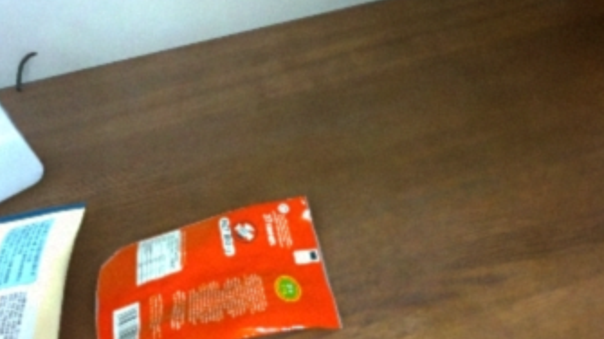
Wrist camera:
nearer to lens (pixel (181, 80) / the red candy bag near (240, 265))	red candy bag near (240, 265)
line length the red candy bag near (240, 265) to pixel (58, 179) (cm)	22.1
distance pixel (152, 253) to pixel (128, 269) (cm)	1.9
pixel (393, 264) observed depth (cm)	31.7
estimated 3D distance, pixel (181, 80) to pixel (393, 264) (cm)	33.0
